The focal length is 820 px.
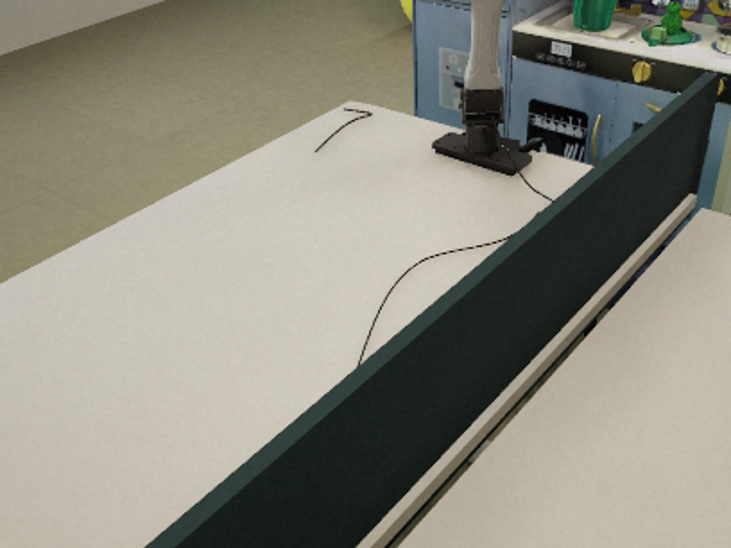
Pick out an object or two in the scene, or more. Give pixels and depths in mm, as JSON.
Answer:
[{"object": "green pan", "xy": [647, 34], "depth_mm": 1697}]

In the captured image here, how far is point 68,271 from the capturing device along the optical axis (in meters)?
1.39

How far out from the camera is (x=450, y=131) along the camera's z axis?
1.75m

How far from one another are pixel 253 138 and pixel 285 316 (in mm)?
2361

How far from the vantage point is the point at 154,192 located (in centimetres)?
315.6

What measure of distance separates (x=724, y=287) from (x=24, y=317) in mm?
1083

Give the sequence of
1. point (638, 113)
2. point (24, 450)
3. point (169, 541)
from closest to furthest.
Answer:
point (169, 541)
point (24, 450)
point (638, 113)

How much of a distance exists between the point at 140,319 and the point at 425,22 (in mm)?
1083

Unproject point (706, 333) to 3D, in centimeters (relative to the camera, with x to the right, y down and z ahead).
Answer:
(48.8, 8.6, 116.6)

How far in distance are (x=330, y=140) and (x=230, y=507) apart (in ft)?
3.77

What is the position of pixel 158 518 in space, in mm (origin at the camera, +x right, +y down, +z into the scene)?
(-238, 282, 955)

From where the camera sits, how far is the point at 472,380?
1002mm

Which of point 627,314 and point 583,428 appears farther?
point 627,314

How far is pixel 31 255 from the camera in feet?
9.31

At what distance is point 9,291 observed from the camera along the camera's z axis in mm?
1348

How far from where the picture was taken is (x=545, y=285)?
1.09m

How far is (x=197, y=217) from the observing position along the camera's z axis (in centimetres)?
150.9

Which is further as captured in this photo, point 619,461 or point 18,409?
point 18,409
